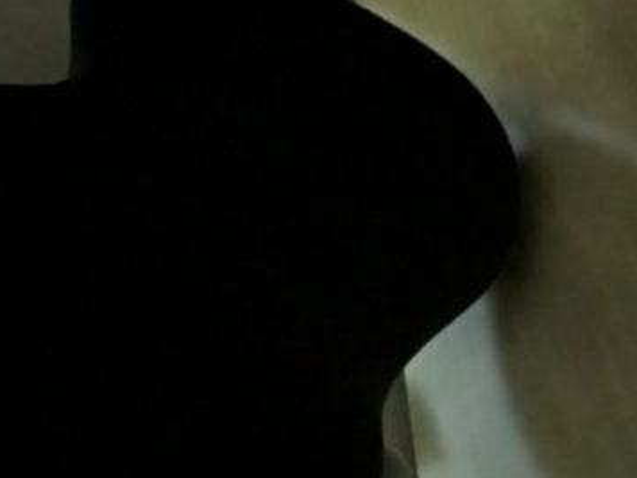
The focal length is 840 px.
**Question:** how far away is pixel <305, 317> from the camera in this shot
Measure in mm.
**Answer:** Approx. 113 mm.

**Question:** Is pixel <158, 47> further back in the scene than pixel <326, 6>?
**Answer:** No.

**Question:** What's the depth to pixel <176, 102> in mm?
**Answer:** Approx. 134 mm.

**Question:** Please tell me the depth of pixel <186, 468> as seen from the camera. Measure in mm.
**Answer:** Approx. 80 mm.

